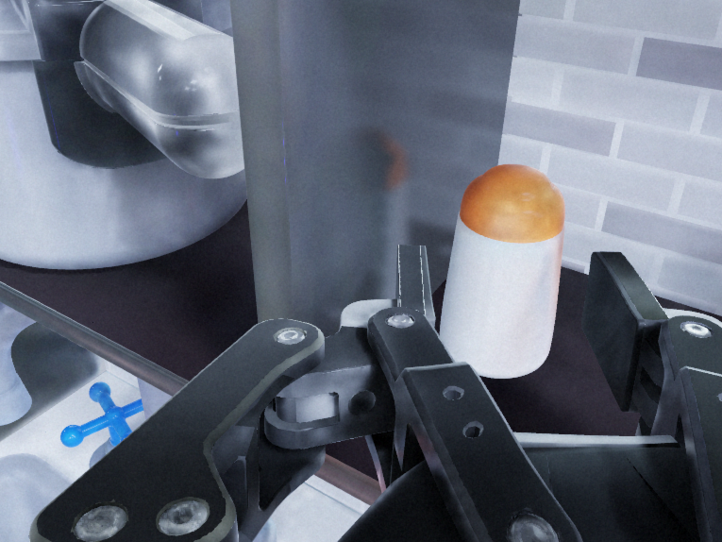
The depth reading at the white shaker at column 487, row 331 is 19.1 cm.
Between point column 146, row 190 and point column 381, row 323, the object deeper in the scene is point column 146, row 190.
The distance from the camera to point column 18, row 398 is 32.9 cm.
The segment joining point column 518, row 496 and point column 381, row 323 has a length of 5.1 cm.
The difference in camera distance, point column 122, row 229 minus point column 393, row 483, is 14.1 cm.
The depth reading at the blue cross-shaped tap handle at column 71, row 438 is 37.7 cm.
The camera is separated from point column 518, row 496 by 7.6 cm.
